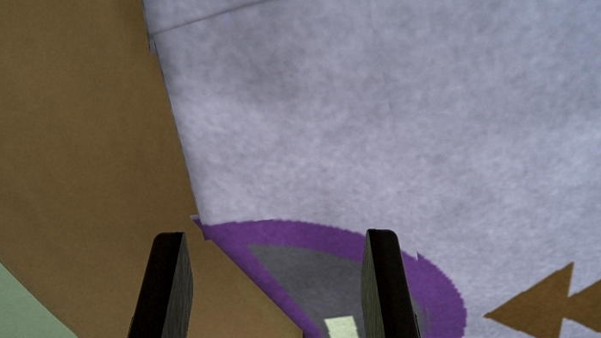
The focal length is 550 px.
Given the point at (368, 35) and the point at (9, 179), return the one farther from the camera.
The point at (9, 179).

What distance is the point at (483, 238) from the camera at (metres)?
Approximately 0.188 m.

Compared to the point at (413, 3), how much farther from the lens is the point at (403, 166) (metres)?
Approximately 0.038 m.

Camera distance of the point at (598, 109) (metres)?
Approximately 0.149 m.

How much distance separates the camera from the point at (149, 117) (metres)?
Approximately 0.252 m.

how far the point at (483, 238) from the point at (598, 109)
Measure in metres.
Approximately 0.058 m.

